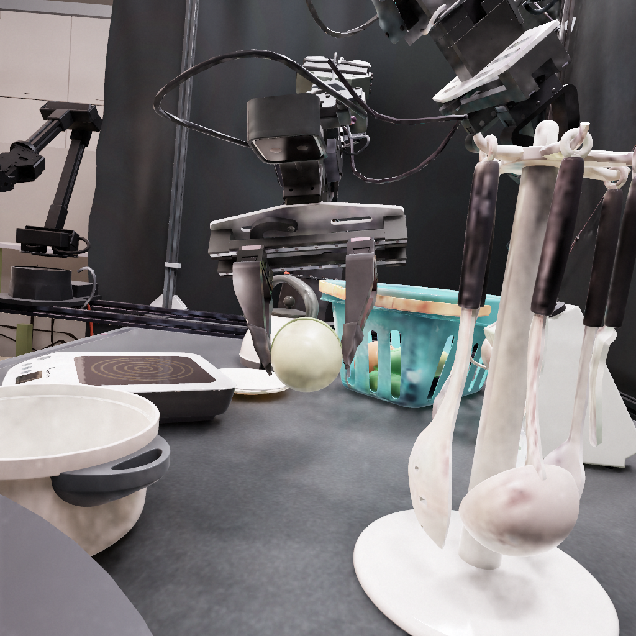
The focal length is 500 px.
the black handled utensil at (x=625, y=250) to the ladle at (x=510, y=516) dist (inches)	4.6
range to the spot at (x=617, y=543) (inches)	11.8
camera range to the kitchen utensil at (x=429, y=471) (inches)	8.8
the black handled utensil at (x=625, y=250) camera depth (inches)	8.0
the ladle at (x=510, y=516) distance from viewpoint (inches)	7.6
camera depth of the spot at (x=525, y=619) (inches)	8.3
